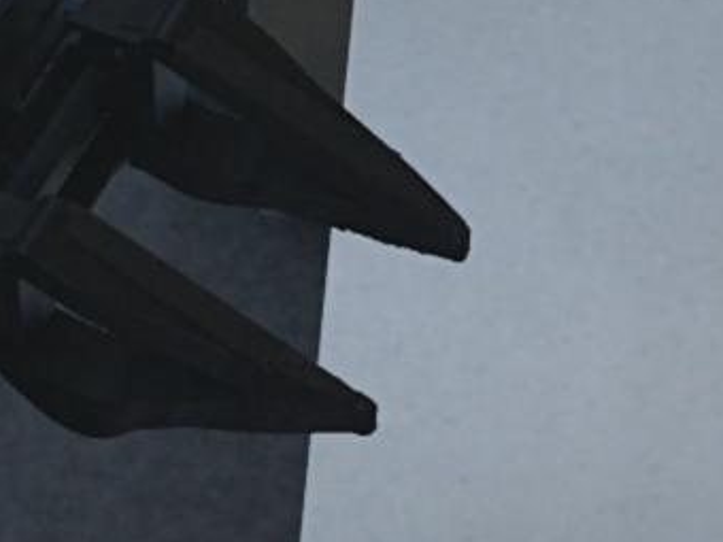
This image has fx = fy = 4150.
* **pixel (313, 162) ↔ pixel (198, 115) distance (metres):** 0.04
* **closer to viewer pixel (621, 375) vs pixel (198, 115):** pixel (198, 115)
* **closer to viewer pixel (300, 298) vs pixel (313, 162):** pixel (313, 162)
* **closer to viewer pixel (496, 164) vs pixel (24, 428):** pixel (496, 164)
